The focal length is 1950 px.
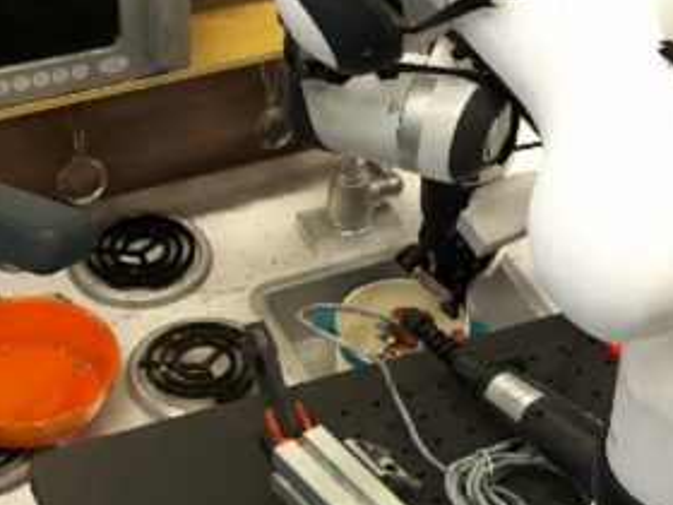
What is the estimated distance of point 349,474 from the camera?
4.251 ft

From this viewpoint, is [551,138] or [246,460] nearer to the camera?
[551,138]

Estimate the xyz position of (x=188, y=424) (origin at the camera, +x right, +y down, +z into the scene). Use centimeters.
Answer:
(-10.4, 12.2, 140.1)

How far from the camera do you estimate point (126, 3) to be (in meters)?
1.595

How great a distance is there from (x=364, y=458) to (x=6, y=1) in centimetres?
50.5

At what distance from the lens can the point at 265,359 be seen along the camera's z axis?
1.389 m

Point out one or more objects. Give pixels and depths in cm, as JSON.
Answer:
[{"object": "microwave door", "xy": [104, 15], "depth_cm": 160.2}, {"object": "hanging round utensil", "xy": [85, 179], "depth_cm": 181.7}, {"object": "black cylinder", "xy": [578, 429], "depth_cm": 132.4}]

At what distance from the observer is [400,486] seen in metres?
1.316

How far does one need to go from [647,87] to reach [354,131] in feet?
2.148

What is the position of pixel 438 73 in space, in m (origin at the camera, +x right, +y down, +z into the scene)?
(0.081, -0.143, 1.547)

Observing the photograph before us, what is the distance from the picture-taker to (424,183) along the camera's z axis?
67.81 inches

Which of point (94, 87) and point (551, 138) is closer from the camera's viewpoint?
point (551, 138)

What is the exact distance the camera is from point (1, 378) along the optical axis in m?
1.686

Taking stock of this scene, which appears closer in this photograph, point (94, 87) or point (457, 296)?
point (94, 87)

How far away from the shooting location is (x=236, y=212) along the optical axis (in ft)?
6.244

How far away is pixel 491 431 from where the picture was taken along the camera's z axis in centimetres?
138.6

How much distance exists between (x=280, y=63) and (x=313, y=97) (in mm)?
278

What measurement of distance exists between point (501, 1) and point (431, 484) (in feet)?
1.435
